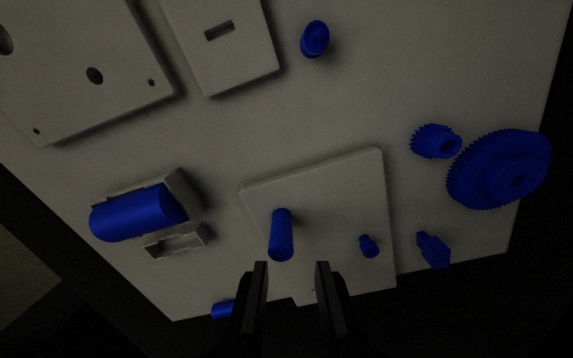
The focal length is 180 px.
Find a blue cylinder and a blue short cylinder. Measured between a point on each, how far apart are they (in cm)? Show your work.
Blue cylinder: at (284, 244), depth ≈ 10.7 cm
Blue short cylinder: at (312, 39), depth ≈ 9.3 cm
Gap across the image ≈ 11.2 cm
Depth gap = 10.7 - 9.3 = 1.4 cm
Distance = √(gap across the image² + depth gap²) = √(11.2² + 1.4²) = 11.3 cm
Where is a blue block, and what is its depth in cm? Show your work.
Pixel: (432, 253)
Opposite edges: (423, 257), (442, 241)
Size in pixels = √((442 - 423)² + (257 - 241)²) = 25 px
Real size ≈ 2.2 cm
Depth = focal length · real size / size in pixels = 180 · 2.2 / 25 = 15.8 cm
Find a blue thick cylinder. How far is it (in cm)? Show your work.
Pixel: (129, 224)
Opposite edges: (129, 193), (143, 234)
Size in pixels = √((143 - 129)² + (234 - 193)²) = 43 px
Real size ≈ 3.1 cm
Depth = focal length · real size / size in pixels = 180 · 3.1 / 43 = 13.0 cm
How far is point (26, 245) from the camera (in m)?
0.183
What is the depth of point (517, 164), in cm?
11.6
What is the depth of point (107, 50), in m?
0.100
